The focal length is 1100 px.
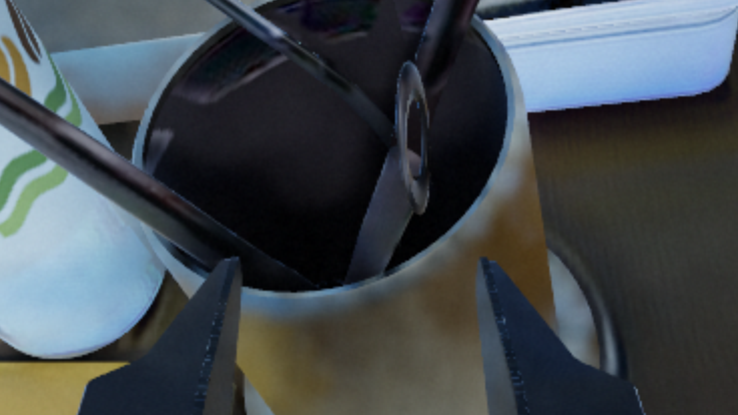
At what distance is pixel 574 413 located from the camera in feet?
0.377

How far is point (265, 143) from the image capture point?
0.296 metres

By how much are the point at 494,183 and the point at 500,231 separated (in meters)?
0.012

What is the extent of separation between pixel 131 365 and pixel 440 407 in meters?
0.153

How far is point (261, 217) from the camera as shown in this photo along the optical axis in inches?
12.26

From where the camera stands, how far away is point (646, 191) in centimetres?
36.0

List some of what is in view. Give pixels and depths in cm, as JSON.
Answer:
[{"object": "tray box", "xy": [556, 43], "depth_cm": 34.7}, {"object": "dark utensil", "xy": [388, 203], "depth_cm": 18.4}]

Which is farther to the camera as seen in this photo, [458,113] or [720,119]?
[720,119]

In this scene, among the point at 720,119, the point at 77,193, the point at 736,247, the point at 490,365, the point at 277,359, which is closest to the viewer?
the point at 490,365

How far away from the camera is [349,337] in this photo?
22.6cm

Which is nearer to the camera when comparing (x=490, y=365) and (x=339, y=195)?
(x=490, y=365)

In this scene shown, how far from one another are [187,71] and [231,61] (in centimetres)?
1.4

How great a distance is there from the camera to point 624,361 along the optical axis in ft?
1.088

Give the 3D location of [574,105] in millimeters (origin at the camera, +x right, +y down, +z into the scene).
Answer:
(71, -35, 378)

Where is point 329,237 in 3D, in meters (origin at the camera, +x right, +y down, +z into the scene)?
(-0.012, 0.009, 0.344)

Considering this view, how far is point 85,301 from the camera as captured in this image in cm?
34.6

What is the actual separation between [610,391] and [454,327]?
12.1 centimetres

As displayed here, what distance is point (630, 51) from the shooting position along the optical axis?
13.79 inches
